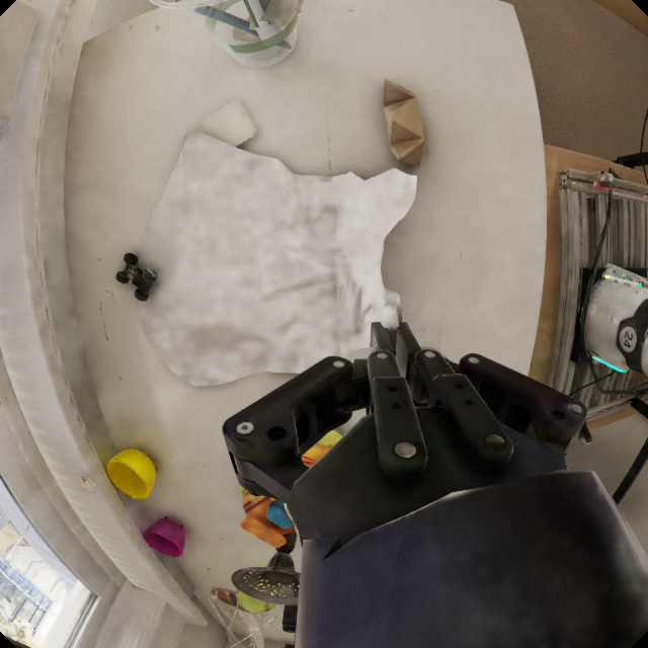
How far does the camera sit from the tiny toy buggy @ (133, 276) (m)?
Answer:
Close to 0.215m.
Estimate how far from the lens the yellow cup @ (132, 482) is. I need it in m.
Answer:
Close to 0.277m.
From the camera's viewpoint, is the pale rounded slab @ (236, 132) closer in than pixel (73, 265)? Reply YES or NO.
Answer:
YES
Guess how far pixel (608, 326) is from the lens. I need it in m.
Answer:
0.335m, roughly.
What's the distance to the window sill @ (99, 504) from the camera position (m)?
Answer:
Roughly 0.221m from the viewpoint.
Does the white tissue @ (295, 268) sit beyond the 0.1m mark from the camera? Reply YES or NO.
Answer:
YES
